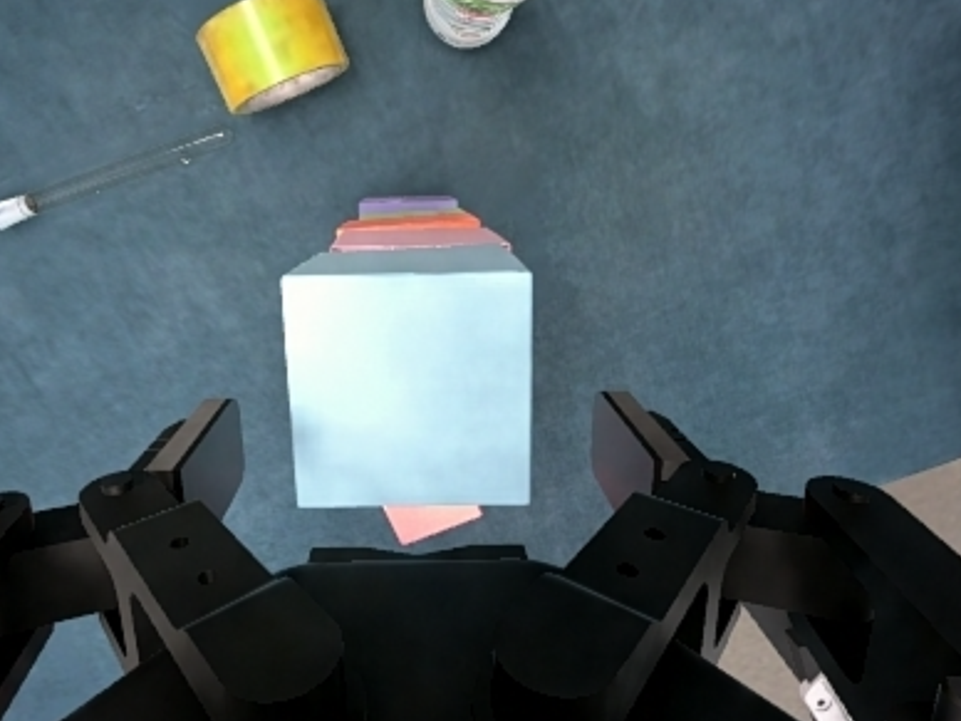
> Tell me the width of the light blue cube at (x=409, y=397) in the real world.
6.8 centimetres
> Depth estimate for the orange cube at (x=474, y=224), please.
29.8 centimetres
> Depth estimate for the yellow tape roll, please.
38.1 centimetres
